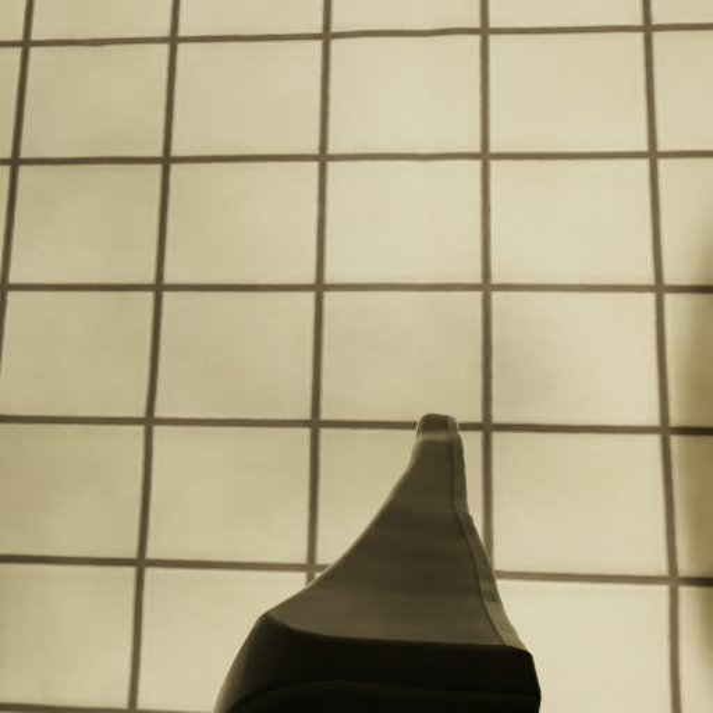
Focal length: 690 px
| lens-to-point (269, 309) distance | 20 centimetres |
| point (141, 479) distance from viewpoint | 20 centimetres |
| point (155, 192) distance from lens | 21 centimetres |
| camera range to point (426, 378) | 19 centimetres |
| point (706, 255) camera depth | 19 centimetres |
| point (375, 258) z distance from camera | 20 centimetres |
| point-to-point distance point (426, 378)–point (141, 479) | 9 centimetres |
